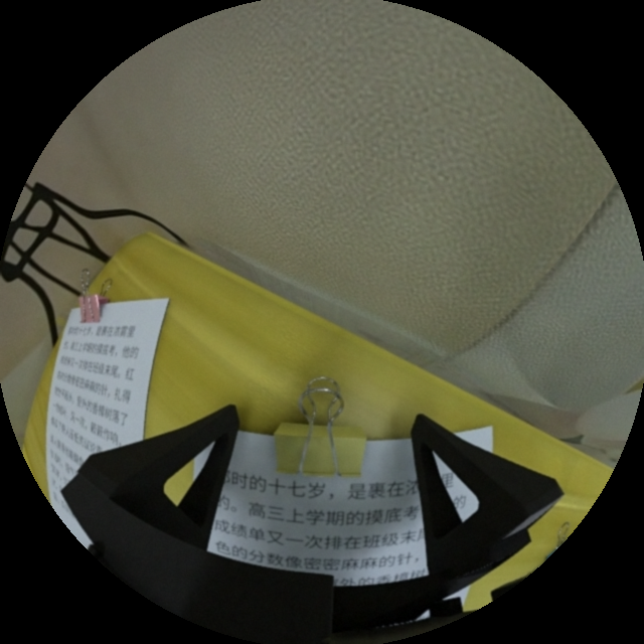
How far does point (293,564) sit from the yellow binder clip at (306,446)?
about 3.6 in
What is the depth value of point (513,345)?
about 3.3 in
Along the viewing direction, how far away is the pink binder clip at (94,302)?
about 6.1 in
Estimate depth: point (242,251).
about 6.0 in
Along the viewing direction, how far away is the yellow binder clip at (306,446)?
about 4.2 in
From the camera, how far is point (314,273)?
about 4.9 in
